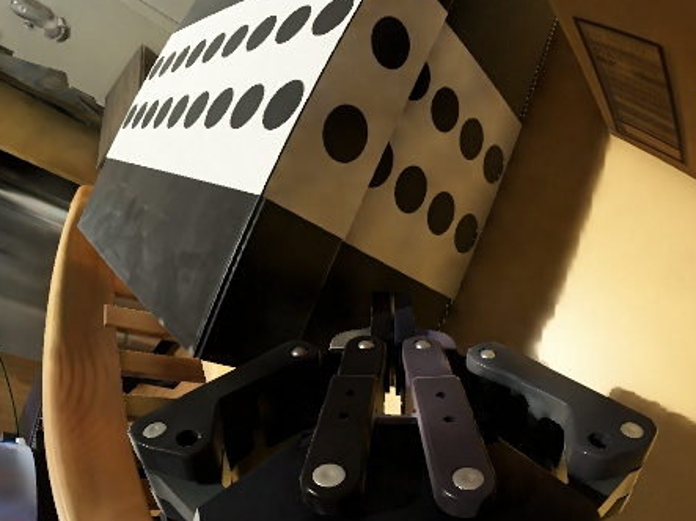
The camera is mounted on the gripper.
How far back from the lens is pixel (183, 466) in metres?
0.090 metres.

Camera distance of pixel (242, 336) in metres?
0.145 metres.

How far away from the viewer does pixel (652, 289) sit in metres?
0.164 metres.

